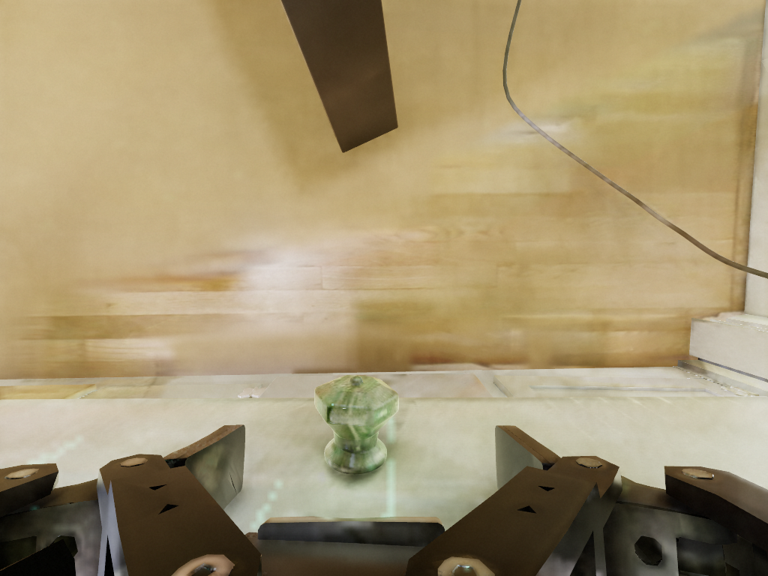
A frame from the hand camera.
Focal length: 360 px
[INFO] lateral correction for the point at (277, 429): left
[INFO] horizontal and vertical TCP correction for the point at (289, 19) (cm; use signs: + is right and down): [-9.2, -36.3]
[INFO] the point at (277, 429) z-depth (cm): 16.0
[INFO] the point at (568, 402) relative to gripper (cm; count right and down and forward as positive): [+10.2, -0.6, +5.5]
[INFO] remaining stroke from the fingertips to the point at (289, 19) (cm): 18.4
